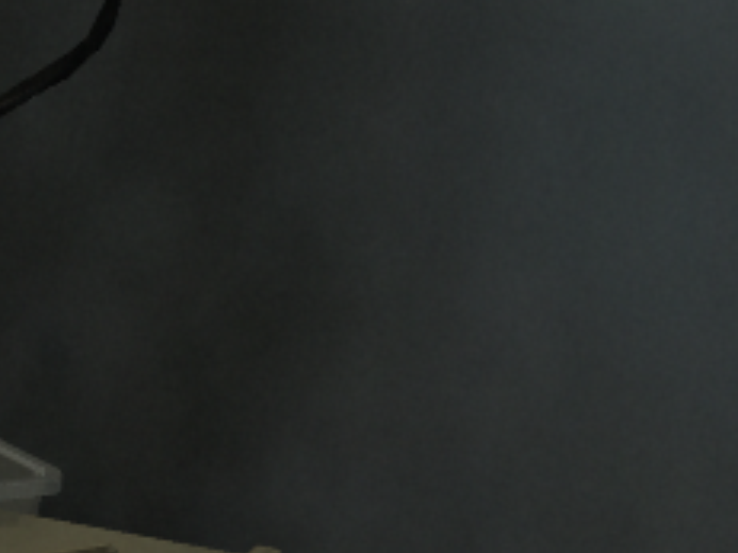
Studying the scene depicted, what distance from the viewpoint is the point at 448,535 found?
1.110 m

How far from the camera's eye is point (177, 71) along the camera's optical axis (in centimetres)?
117.6

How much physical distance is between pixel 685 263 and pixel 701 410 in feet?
0.210

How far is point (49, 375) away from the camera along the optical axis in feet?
4.082

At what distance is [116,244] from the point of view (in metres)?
1.209

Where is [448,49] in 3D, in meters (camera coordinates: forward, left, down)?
(1.084, -0.036, -0.104)

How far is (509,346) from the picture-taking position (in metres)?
1.081

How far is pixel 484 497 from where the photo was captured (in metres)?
1.097

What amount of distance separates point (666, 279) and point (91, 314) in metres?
0.333

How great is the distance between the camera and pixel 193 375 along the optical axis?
1188 millimetres

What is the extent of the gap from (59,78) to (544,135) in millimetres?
452

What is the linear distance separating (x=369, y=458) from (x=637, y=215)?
0.188 m

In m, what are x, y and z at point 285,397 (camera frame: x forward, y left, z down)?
(1.156, 0.041, 0.059)

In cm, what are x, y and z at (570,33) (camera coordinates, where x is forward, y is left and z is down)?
(104.8, -8.9, -10.7)

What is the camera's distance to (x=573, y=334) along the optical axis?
1.062m

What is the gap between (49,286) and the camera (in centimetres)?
123.8

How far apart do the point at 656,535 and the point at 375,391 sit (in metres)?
0.158

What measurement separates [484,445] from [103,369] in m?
0.231
